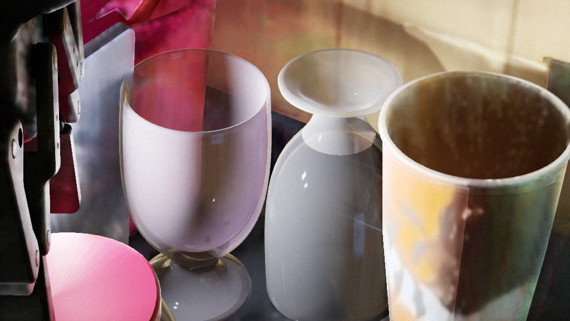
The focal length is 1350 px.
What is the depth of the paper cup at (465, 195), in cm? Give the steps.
Physical size ~ 7.5 cm
Endpoints: (383, 195), (559, 195)
Size in pixels = 559 - 383 = 176 px
Depth = focal length * physical size / size in pixels = 1350 * 7.5 / 176 = 57.5 cm
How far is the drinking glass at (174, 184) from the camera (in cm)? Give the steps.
Physical size ~ 6.6 cm
Endpoints: (122, 184), (267, 184)
Size in pixels = 267 - 122 = 145 px
Depth = focal length * physical size / size in pixels = 1350 * 6.6 / 145 = 61.4 cm
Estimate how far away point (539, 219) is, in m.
0.57
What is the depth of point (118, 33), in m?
0.59
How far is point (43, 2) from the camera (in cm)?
39.2
